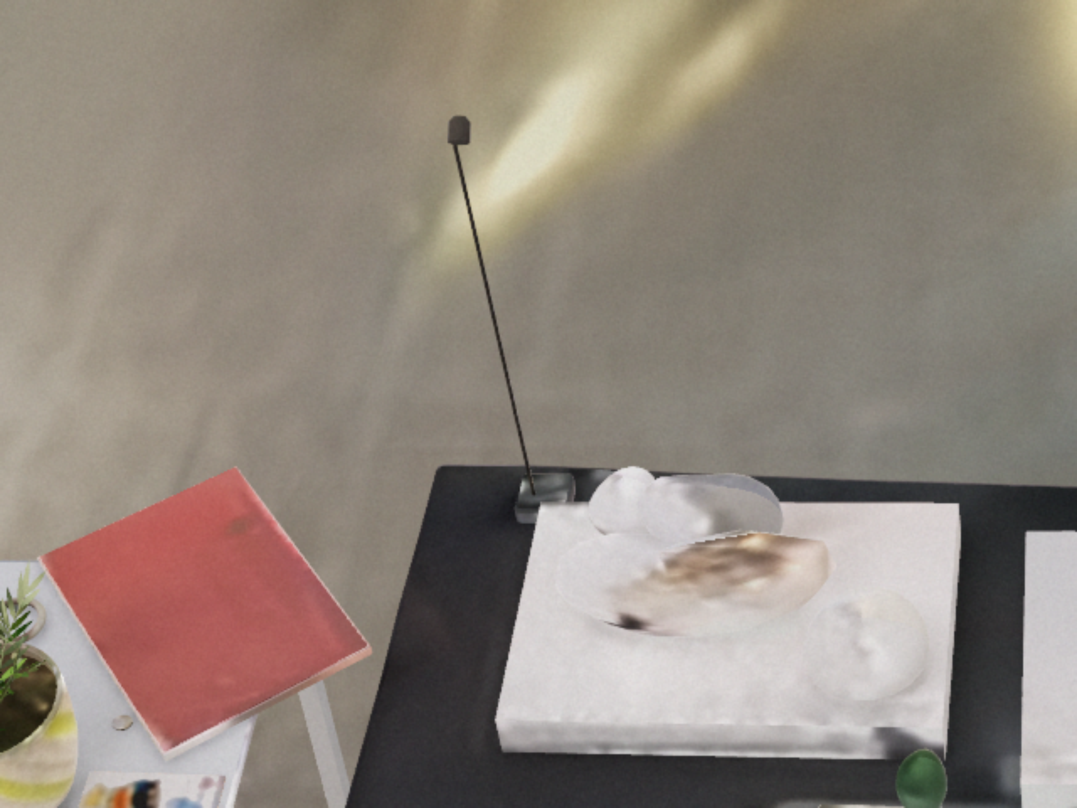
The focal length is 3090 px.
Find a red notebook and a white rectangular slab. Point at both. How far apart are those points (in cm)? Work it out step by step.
Red notebook: at (212, 581), depth: about 358.8 cm
White rectangular slab: at (670, 583), depth: about 333.5 cm
Difference in the image plane: about 52.0 cm
Depth difference = 358.8 - 333.5 = 25.3 cm
Distance = sqrt(difference in the image plane^2 + depth difference^2) = sqrt(52.0^2 + 25.3^2) = 57.8 cm
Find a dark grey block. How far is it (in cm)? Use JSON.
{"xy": [561, 483], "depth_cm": 365.7}
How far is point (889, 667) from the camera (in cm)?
326.2
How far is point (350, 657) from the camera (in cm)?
346.9
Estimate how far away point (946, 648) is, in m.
3.338
